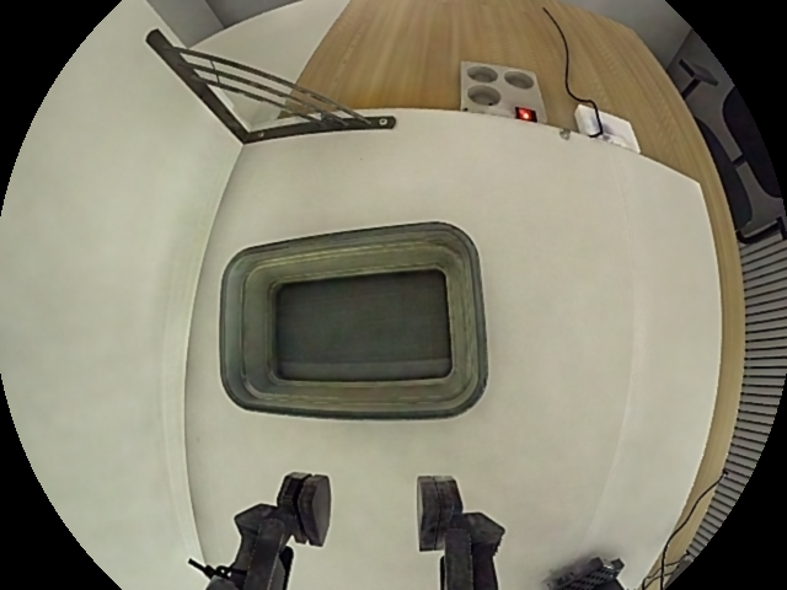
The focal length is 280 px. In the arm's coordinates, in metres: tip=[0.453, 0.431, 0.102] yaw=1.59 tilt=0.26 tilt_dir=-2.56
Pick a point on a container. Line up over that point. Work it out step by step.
Container: pixel (392, 355)
Spot straight below the gripper: (393, 440)
Offset right in the image: about -0.001 m
Offset up in the image: about 0.068 m
Image right, in the arm's axes = (cos(yaw), sin(yaw)) = (cos(1.59), sin(1.59)) = (-0.019, 1.000)
Image up, in the arm's axes = (-sin(yaw), cos(yaw)) = (-1.000, -0.019)
Move = offset right * image right + offset up * image up = -0.001 * (-0.019, 1.000) + 0.068 * (-1.000, -0.019) = (-0.068, -0.002) m
Goal = tip + move = (0.453, 0.431) + (-0.068, -0.002) = (0.385, 0.429) m
Length of the move = sqrt((-0.068)^2 + (-0.002)^2) = 0.068 m
Lined up before moving (within 0.02 m)? 0.068 >= 0.02, so no
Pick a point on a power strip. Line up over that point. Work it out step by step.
Power strip: pixel (503, 101)
Spot straight below the gripper: (393, 440)
Offset right in the image: about 0.118 m
Offset up in the image: about 0.322 m
Image right, in the arm's axes = (cos(yaw), sin(yaw)) = (cos(1.59), sin(1.59)) = (-0.019, 1.000)
Image up, in the arm's axes = (-sin(yaw), cos(yaw)) = (-1.000, -0.019)
Move = offset right * image right + offset up * image up = 0.118 * (-0.019, 1.000) + 0.322 * (-1.000, -0.019) = (-0.324, 0.112) m
Goal = tip + move = (0.453, 0.431) + (-0.324, 0.112) = (0.129, 0.543) m
Length of the move = sqrt((-0.324)^2 + 0.112^2) = 0.343 m
Lined up before moving (within 0.02 m)? 0.343 >= 0.02, so no
